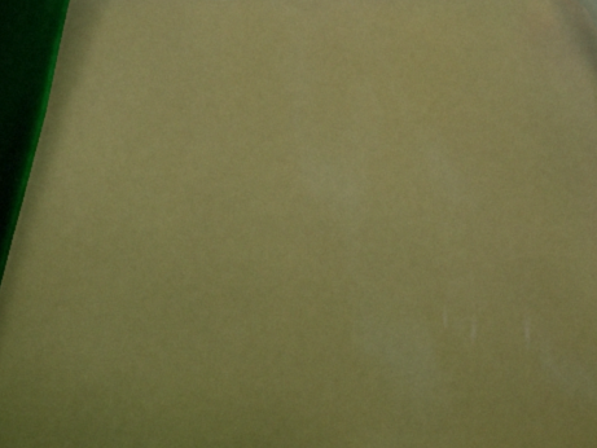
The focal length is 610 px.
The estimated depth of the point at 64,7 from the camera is 72 millimeters.
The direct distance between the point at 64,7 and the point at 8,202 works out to 27 millimeters.
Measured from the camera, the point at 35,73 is 68 millimeters away.
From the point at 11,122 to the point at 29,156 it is 5 millimeters.
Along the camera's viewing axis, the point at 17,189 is 61 millimeters out.
